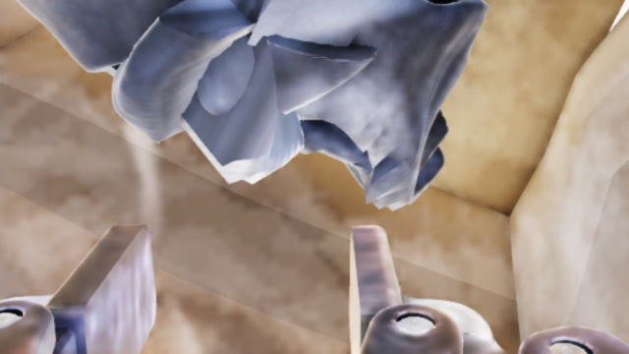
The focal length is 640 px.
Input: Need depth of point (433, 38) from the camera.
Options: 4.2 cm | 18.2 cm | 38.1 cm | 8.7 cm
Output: 18.2 cm
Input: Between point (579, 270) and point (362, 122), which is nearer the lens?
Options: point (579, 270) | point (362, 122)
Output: point (362, 122)
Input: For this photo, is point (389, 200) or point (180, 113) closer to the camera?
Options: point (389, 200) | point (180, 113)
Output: point (180, 113)
